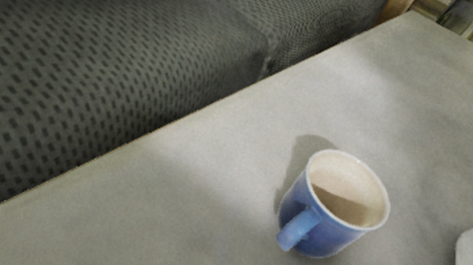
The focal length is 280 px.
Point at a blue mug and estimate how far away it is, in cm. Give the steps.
Position in the image: (344, 191)
Opposite edges: (303, 255), (364, 163)
Size in pixels = √((364 - 303)² + (255 - 163)²) = 110 px
Real size ≈ 8.3 cm
Distance from the camera = focal length × real size / size in pixels = 280 × 8.3 / 110 = 21.1 cm
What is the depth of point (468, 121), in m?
0.458
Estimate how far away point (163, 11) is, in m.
0.424
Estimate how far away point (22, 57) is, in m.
0.279
